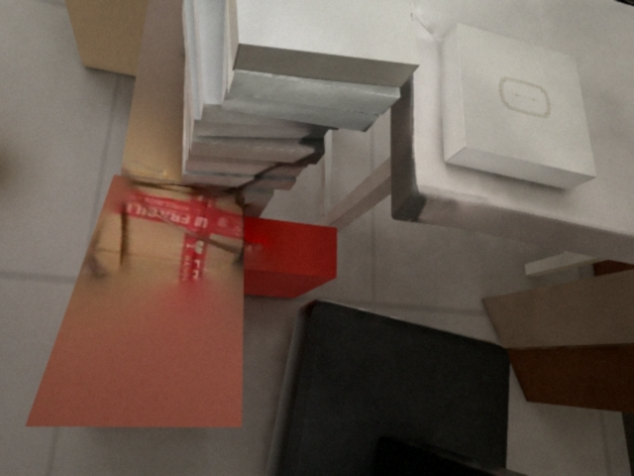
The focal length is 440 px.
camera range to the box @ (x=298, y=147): 65 centimeters
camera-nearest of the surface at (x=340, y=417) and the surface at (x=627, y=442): the surface at (x=340, y=417)
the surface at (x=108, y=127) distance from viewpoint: 120 centimeters
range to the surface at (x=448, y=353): 112 centimeters
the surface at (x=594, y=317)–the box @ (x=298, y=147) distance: 90 centimeters
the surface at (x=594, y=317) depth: 111 centimeters
